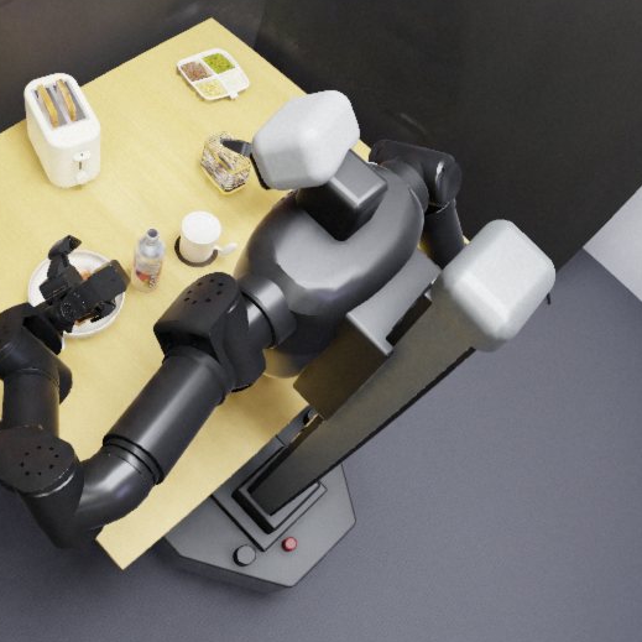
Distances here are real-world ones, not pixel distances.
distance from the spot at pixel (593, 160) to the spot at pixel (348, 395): 161 cm
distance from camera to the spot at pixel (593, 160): 225 cm
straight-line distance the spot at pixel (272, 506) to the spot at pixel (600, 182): 155 cm
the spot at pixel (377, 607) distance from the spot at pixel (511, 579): 50 cm
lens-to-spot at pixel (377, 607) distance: 209 cm
